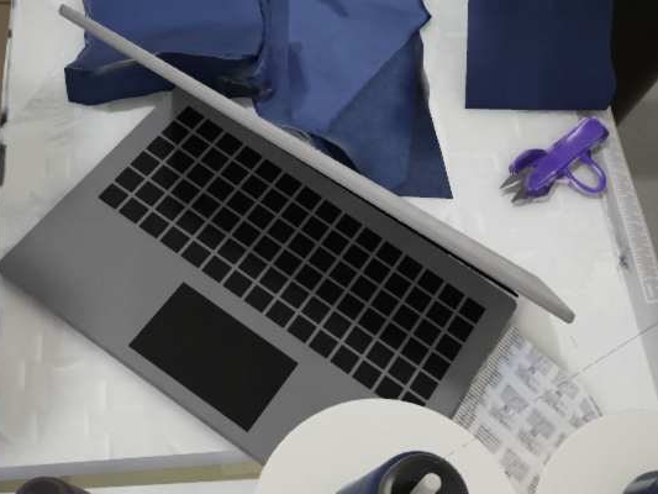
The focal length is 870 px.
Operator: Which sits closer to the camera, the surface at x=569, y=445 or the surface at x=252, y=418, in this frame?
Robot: Looks like the surface at x=569, y=445.
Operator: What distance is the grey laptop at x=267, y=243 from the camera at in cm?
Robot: Depth: 64.2 centimeters.
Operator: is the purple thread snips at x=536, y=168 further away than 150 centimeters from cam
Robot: no
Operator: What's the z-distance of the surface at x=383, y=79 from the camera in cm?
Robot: Roughly 74.0 centimeters from the viewpoint.
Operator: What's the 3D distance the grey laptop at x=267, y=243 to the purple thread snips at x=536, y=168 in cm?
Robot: I get 23.6 centimeters.
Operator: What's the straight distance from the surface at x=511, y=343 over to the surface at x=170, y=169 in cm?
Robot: I'd say 28.4 centimeters.
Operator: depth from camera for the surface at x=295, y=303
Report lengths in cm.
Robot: Roughly 62.6 centimeters.
